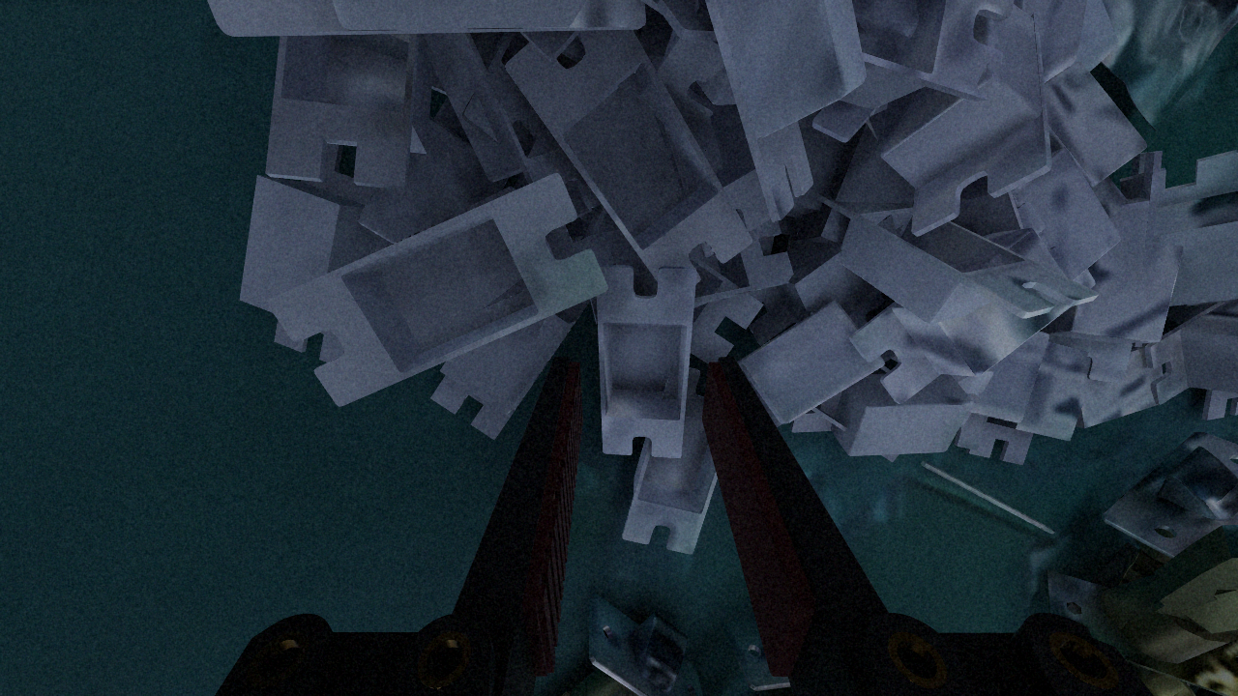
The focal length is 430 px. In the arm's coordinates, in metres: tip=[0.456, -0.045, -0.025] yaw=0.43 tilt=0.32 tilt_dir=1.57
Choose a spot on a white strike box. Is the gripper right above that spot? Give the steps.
White strike box: at (636, 339)
Where the gripper would land: (637, 383)
Error right in the picture ≈ -0.001 m
Error up in the picture ≈ 0.016 m
Picture right, in the arm's axes = (cos(yaw), sin(yaw)) = (cos(0.43), sin(0.43)) = (0.909, 0.417)
Picture up, in the arm's axes = (-sin(yaw), cos(yaw)) = (-0.417, 0.909)
Move = error right * picture right + error up * picture up = -0.001 * (0.909, 0.417) + 0.016 * (-0.417, 0.909) = (-0.008, 0.014) m
Target = tip + move = (0.456, -0.045) + (-0.008, 0.014) = (0.448, -0.031) m
Length of the move = sqrt((-0.008)^2 + 0.014^2) = 0.016 m
Lined up (within 0.02 m)? 0.016 < 0.02, so yes
